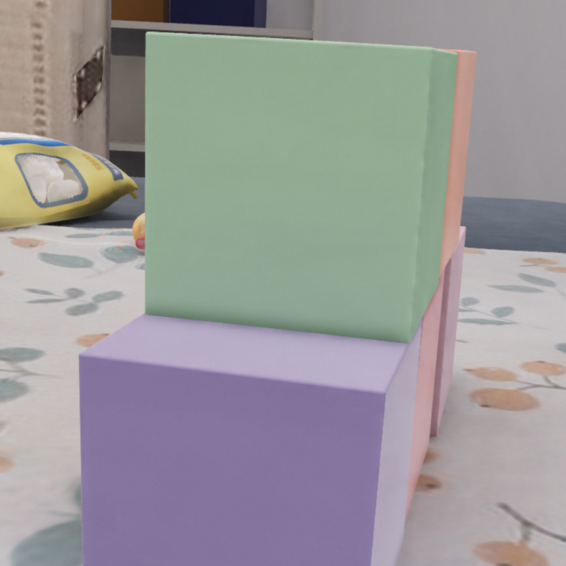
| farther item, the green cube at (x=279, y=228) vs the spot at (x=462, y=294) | spot at (x=462, y=294) |
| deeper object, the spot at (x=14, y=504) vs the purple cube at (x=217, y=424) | spot at (x=14, y=504) |
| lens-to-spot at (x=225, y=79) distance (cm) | 24 |
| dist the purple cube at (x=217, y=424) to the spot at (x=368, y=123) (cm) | 8 |
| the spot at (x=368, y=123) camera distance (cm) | 23 |
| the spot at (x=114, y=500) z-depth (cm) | 23 |
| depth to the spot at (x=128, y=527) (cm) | 23 |
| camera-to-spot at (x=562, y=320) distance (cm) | 54 |
